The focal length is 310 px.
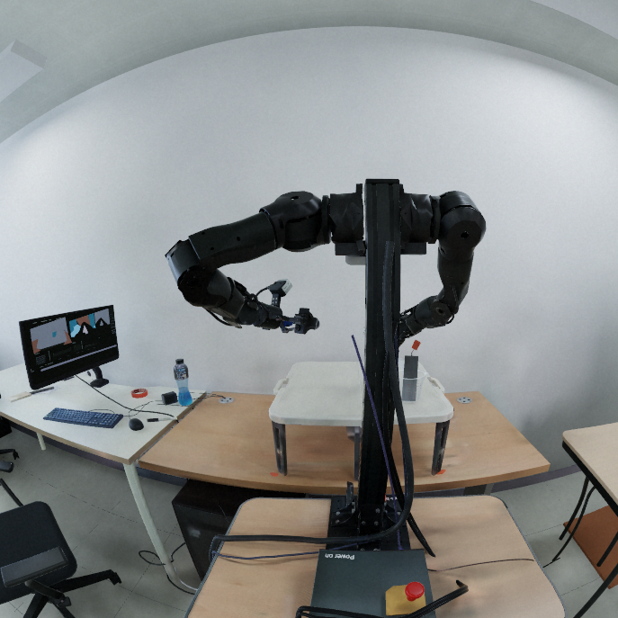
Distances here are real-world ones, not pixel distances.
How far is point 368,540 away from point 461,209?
2.254 feet

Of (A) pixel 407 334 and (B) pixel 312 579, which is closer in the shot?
(B) pixel 312 579

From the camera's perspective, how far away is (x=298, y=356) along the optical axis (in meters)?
1.52

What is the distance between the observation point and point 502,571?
39.7 cm

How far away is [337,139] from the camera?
136.7cm

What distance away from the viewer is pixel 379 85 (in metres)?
1.30

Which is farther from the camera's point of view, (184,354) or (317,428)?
(184,354)

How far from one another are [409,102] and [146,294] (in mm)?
1745

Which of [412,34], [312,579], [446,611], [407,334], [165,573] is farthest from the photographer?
[412,34]

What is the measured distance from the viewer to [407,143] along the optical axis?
1329 mm

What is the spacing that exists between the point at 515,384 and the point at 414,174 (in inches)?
48.19

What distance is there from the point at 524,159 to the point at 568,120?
0.54 metres

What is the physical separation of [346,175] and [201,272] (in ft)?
3.72

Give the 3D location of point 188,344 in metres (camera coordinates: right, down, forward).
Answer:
(-0.647, 0.188, 1.586)

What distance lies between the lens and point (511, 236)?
1.32m

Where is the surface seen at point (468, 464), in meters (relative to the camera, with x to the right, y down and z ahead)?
(0.513, 0.505, 0.834)

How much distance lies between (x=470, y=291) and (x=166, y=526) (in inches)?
81.22

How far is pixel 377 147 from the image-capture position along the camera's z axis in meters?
1.35

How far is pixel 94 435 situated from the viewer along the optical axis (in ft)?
3.21

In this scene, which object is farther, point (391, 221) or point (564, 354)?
point (564, 354)

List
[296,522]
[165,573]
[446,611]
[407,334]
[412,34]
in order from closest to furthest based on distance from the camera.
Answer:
[446,611] < [296,522] < [407,334] < [165,573] < [412,34]

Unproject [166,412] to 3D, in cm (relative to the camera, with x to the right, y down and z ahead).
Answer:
(-64.5, 46.8, 126.6)

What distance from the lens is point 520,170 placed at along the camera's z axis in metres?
1.26
